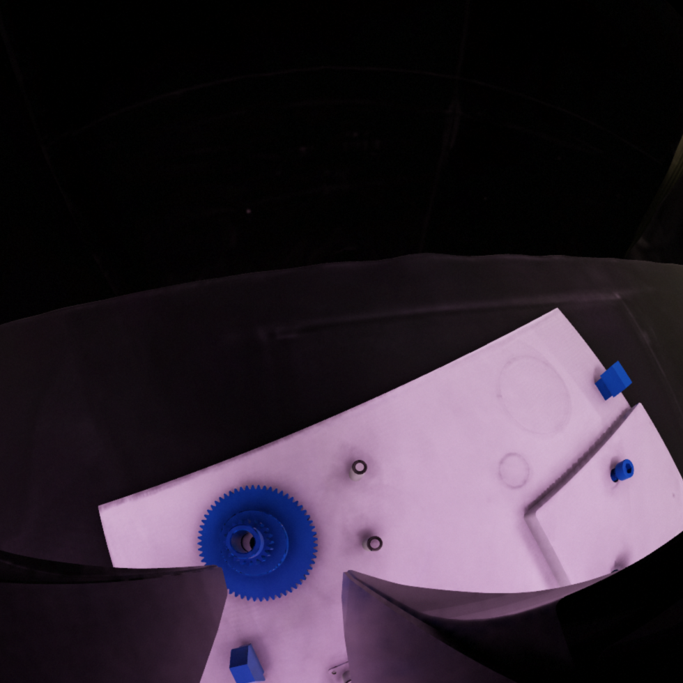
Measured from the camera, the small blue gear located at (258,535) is 4.9 inches away.
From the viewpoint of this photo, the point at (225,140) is 19.8 inches away.
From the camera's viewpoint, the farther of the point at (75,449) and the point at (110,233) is the point at (110,233).
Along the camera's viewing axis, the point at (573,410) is 8.4 inches out.
